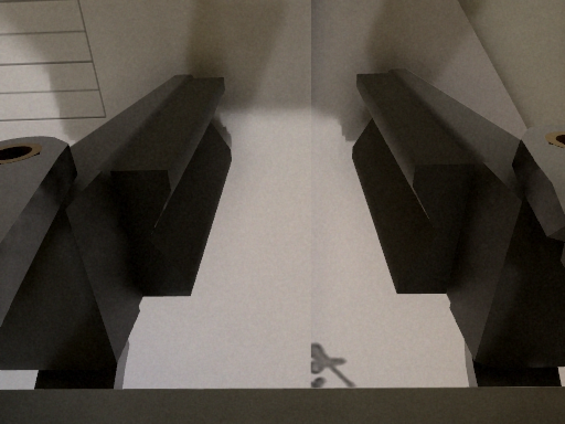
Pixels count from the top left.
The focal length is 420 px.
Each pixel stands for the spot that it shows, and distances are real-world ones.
[INFO] straight-line distance point <424, 313> to point <180, 44>: 11.7 centimetres
[INFO] farther from camera (point <406, 213> vs point <19, 16>): point <19, 16>
[INFO] measured depth of point <128, 251>: 6.0 centimetres
